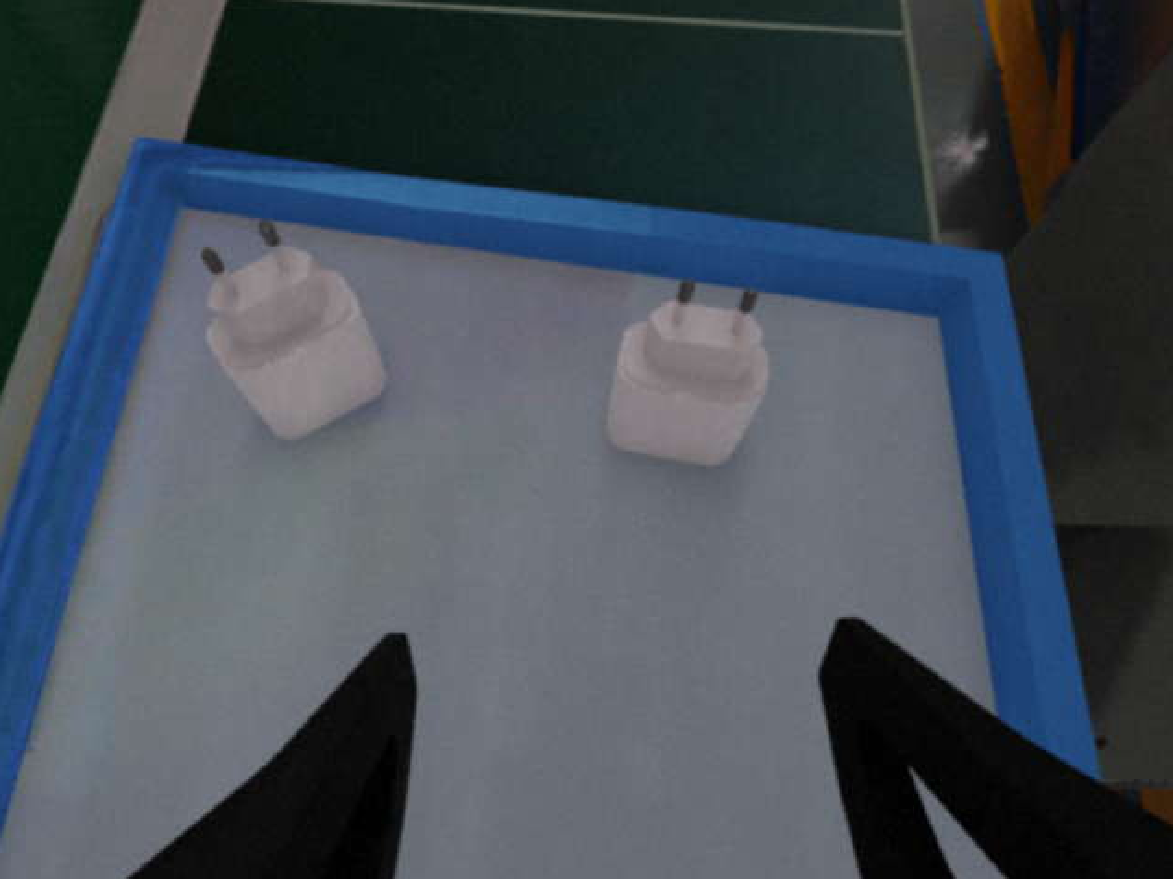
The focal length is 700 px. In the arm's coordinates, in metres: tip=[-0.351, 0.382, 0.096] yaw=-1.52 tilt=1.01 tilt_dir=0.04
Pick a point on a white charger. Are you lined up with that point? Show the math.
White charger: at (350, 368)
Where the gripper would land if lowered vertically: (581, 715)
Gap right in the picture ~ -0.082 m
Gap up in the picture ~ 0.119 m
Picture right, in the arm's axes = (cos(yaw), sin(yaw)) = (cos(-1.52), sin(-1.52)) = (0.051, -0.999)
Picture up, in the arm's axes = (-sin(yaw), cos(yaw)) = (0.999, 0.051)
Move = gap right * picture right + gap up * picture up = -0.082 * (0.051, -0.999) + 0.119 * (0.999, 0.051) = (0.115, 0.088) m
Target = tip + move = (-0.351, 0.382) + (0.115, 0.088) = (-0.236, 0.470) m
Distance to move = sqrt(0.115**2 + 0.088**2) = 0.145 m
Lined up (within 0.02 m)? 0.145 >= 0.02, so no
